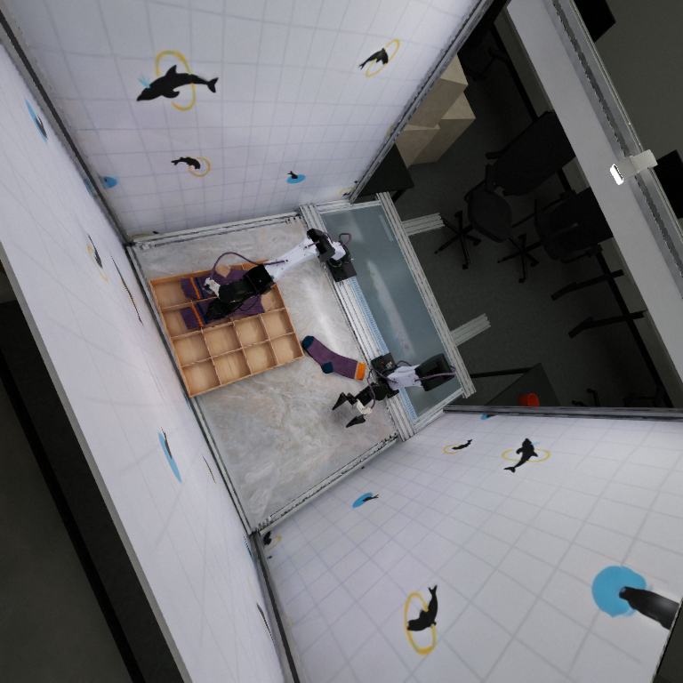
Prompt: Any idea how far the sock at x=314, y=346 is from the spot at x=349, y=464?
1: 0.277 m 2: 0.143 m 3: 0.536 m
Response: 3: 0.536 m

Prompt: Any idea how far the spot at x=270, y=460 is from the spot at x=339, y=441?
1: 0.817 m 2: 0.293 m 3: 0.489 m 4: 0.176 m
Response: 2: 0.293 m

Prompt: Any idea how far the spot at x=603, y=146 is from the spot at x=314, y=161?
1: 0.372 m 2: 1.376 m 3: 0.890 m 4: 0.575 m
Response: 3: 0.890 m

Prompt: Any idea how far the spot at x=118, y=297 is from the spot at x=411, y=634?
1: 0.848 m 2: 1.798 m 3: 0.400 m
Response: 1: 0.848 m

